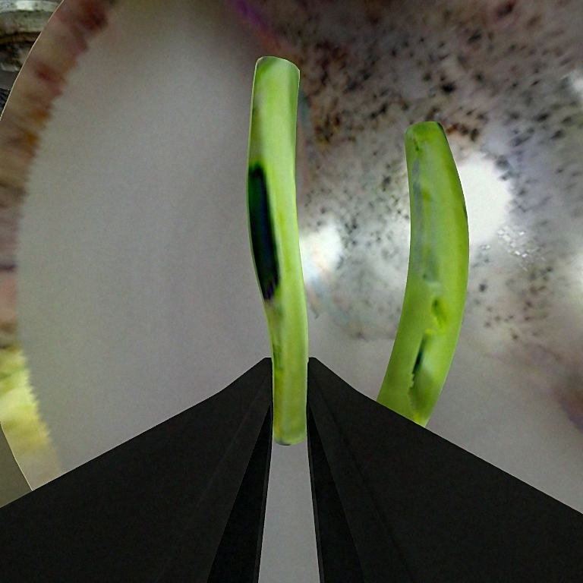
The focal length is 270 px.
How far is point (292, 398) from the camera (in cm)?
7.9
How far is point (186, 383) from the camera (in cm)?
10.1
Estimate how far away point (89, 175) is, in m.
0.062
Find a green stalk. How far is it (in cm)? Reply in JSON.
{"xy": [270, 233], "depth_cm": 6.5}
